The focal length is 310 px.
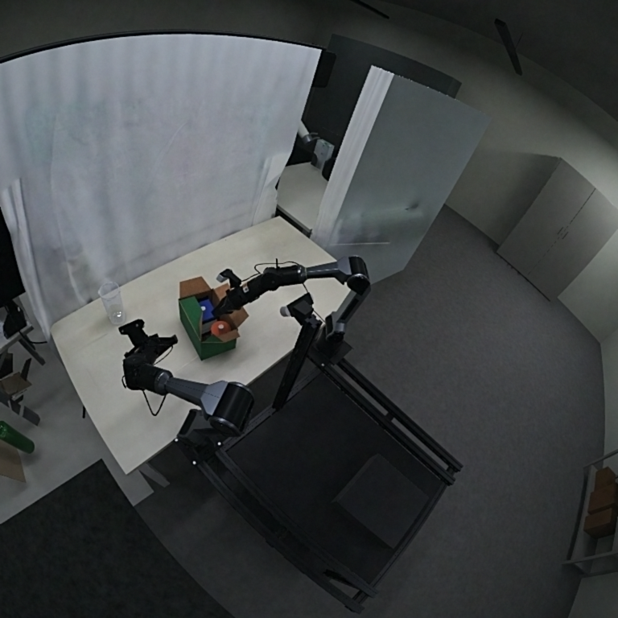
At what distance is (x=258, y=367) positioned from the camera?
1137mm

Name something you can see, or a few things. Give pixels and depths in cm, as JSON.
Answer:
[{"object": "clear plastic pitcher", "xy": [107, 289], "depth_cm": 99.4}, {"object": "box", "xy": [195, 290], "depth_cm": 110.7}]

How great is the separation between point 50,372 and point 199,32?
200.4 centimetres

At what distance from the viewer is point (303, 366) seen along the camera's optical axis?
2.063 m

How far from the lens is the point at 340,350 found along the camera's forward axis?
1.231m

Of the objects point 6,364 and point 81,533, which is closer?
point 81,533

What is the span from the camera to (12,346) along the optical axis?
4.776 ft

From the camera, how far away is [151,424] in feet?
2.907

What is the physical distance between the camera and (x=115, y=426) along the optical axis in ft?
2.747

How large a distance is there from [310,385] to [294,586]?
45.50 inches

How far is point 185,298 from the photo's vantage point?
108.0 centimetres

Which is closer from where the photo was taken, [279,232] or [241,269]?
[241,269]

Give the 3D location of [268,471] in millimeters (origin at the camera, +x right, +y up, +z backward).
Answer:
(-133, -531, -914)

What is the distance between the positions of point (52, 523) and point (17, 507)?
0.862 feet

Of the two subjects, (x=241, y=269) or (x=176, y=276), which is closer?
(x=176, y=276)

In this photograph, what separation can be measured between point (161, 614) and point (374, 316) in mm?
2543

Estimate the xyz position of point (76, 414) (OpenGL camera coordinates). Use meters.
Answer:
(-1.366, -0.618, -1.402)

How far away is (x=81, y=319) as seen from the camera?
1027mm
